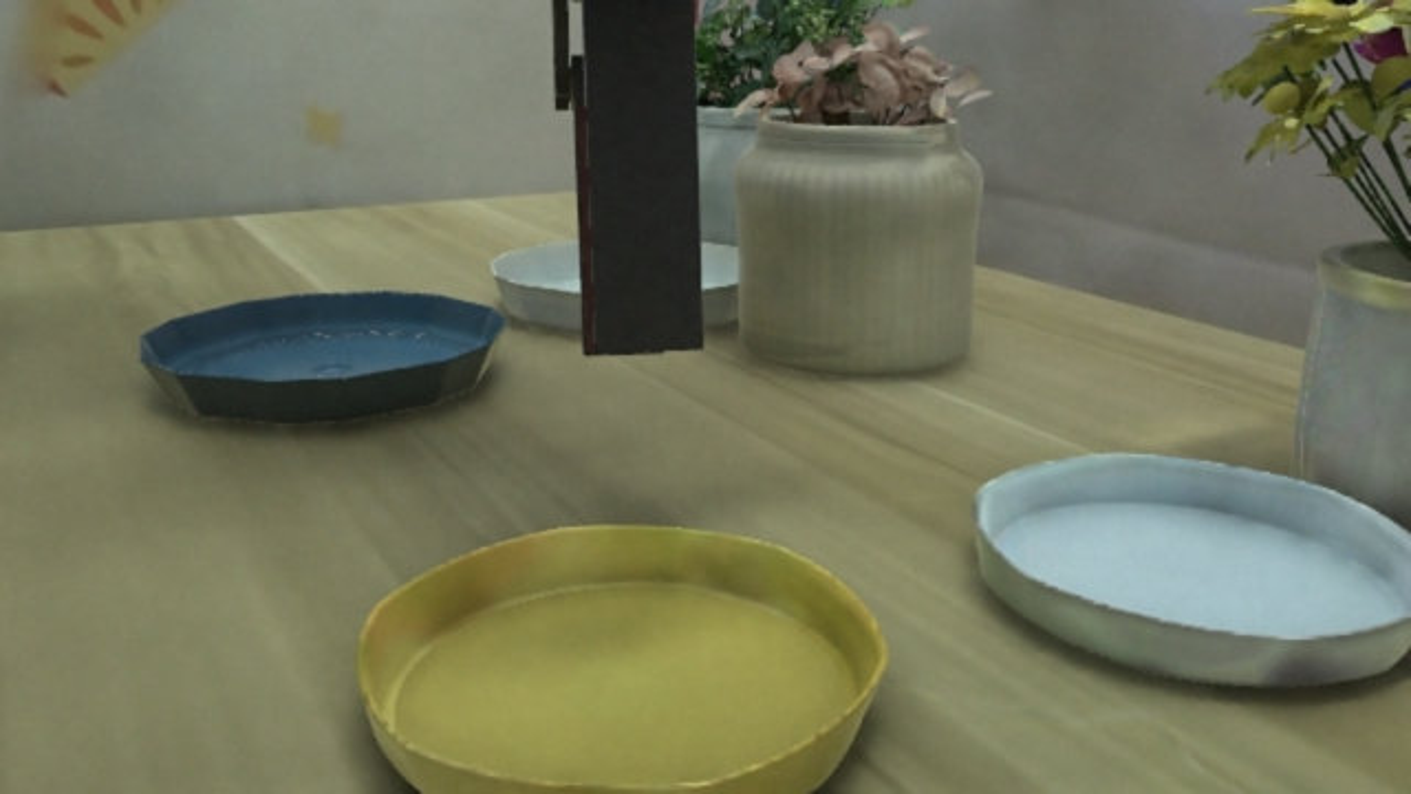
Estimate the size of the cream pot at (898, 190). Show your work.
Real size ≈ 13.8 cm
Opposite edges: (841, 374), (869, 24)
Apparent size = √((869 - 841)² + (374 - 24)²) = 351 px
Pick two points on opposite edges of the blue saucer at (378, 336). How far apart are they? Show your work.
Real size ≈ 12.4 cm
Opposite edges: (143, 367), (498, 348)
Apparent size = √((498 - 143)² + (367 - 348)²) = 356 px
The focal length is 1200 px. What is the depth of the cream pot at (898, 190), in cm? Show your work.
Distance = focal length · real size / apparent size = 1200 · 13.8 / 351 = 47.2 cm
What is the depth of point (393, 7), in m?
0.870
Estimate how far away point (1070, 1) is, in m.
0.638
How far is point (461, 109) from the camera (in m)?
0.918
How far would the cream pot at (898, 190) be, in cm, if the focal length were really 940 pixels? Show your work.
Distance = focal length · real size / apparent size = 940 · 13.8 / 351 = 37.0 cm
